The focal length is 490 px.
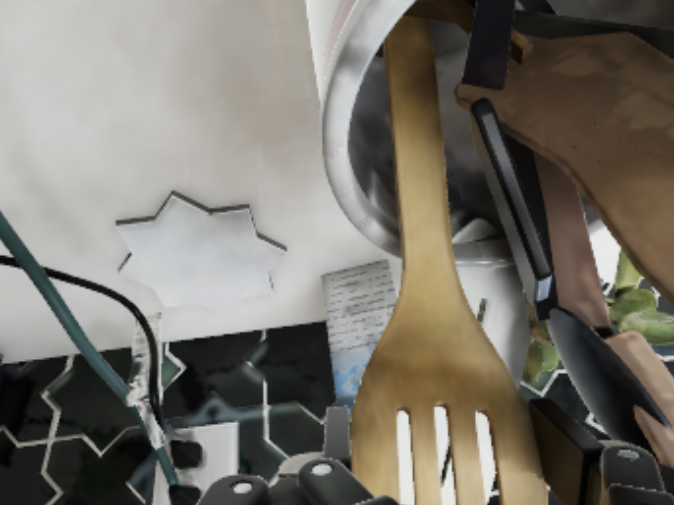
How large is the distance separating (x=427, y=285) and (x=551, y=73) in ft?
0.27

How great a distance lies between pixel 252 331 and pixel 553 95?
41.8 cm

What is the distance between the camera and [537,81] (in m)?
0.18

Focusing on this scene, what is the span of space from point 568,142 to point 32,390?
55.1 centimetres

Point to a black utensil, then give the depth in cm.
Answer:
(490, 126), 17.0 cm

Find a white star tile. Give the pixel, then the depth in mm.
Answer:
[234,260], 438 mm

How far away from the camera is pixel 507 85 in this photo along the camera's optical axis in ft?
0.59

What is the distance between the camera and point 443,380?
15.9 cm

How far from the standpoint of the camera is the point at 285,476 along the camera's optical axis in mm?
117

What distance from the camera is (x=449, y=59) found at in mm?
331

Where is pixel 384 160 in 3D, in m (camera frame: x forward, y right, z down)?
(0.247, 0.024, -0.042)

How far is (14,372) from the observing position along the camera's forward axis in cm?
51.9

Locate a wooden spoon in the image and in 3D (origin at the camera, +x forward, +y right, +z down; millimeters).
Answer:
(429, 372), at (161, 32, 42)

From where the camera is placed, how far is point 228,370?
1.630 feet

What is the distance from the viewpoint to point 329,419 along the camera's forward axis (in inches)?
5.60

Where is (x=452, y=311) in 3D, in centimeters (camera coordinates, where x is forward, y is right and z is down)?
(17.2, 4.2, 2.2)
